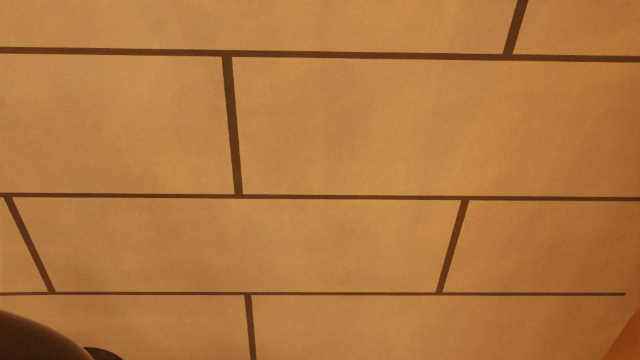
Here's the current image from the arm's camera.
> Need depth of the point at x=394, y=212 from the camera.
14.5 centimeters
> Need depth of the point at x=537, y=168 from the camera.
13.5 centimeters
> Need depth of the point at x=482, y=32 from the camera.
11.1 centimeters
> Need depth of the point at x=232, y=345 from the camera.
18.5 centimeters
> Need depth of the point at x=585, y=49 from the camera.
11.4 centimeters
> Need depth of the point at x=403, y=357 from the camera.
19.3 centimeters
